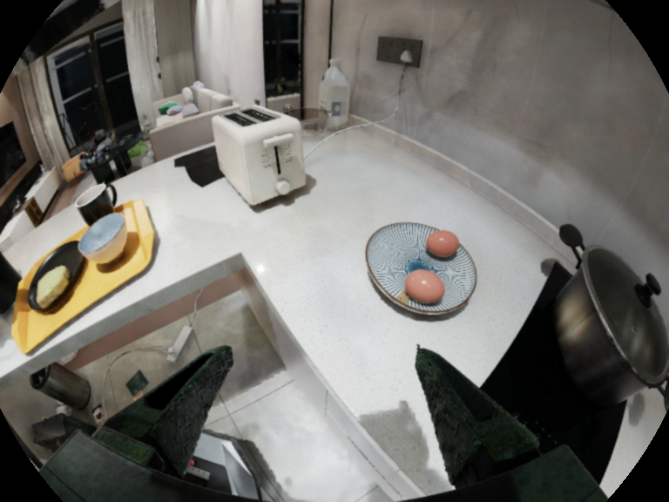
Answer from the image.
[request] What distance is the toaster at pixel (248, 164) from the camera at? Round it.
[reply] 41 cm.
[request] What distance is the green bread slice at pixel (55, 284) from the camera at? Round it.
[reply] 26 cm.
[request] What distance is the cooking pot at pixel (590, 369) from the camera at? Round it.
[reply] 20 cm.
